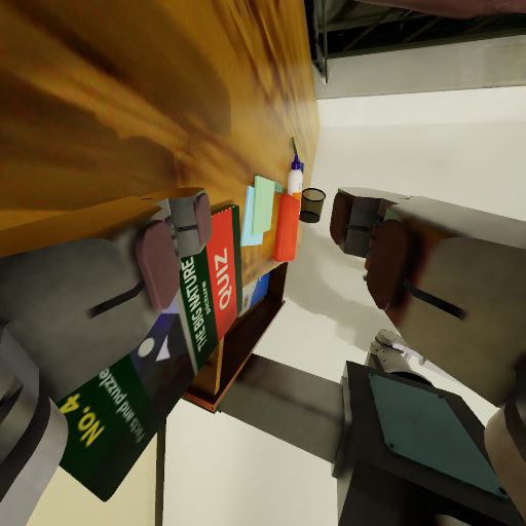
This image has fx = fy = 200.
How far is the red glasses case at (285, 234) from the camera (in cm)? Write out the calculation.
Real size ~ 16.3 cm
Endpoints: (283, 261), (290, 195)
Size in pixels = sqrt((290 - 283)**2 + (261 - 195)**2) = 66 px
Distance from the camera = focal length * real size / size in pixels = 200 * 16.3 / 66 = 49.4 cm
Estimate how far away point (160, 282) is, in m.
0.07
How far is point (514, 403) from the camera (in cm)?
3.9
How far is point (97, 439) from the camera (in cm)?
13.3
